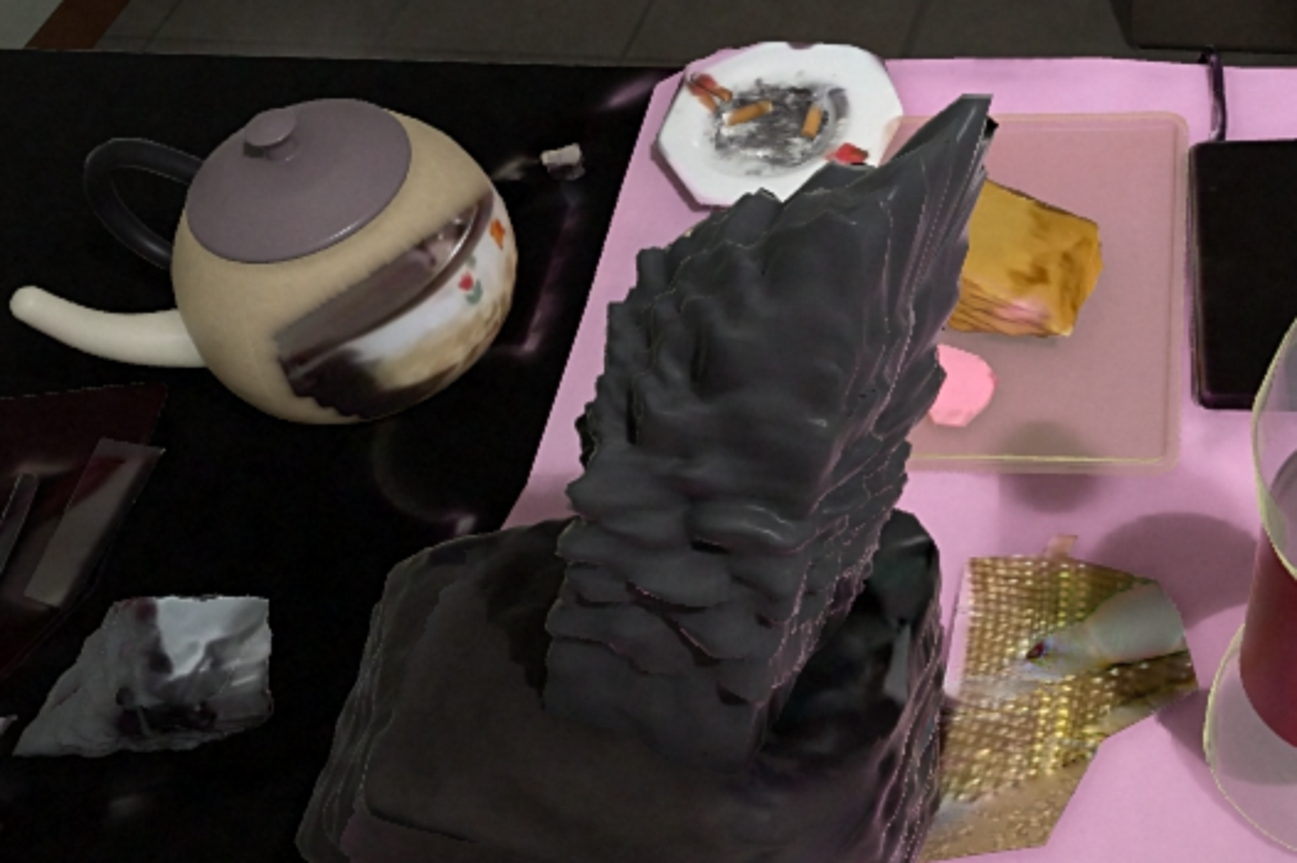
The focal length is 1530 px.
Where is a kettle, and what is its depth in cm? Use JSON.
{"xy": [311, 279], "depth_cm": 71.4}
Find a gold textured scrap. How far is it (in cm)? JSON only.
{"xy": [1004, 738], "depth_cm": 59.2}
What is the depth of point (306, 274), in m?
0.714
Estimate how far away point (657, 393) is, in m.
0.351
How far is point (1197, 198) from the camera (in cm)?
73.7
